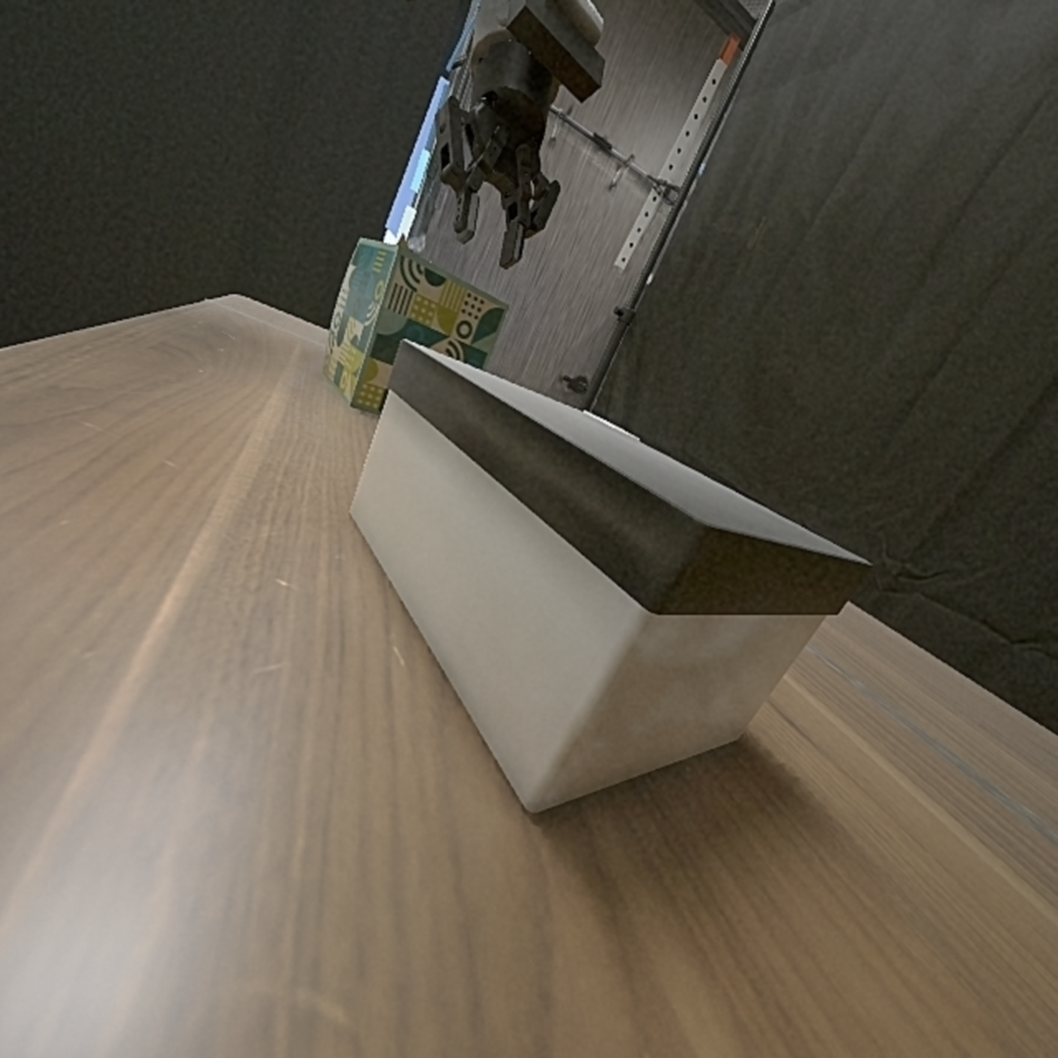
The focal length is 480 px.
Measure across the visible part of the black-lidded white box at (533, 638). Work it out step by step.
Actual span ≈ 14.8 cm
Edges: (375, 557), (731, 741)
Apparent span = √((731 − 375)² + (741 − 557)²) = 401 px
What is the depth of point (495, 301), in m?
0.429
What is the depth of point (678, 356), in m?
0.950
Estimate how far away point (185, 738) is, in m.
0.099
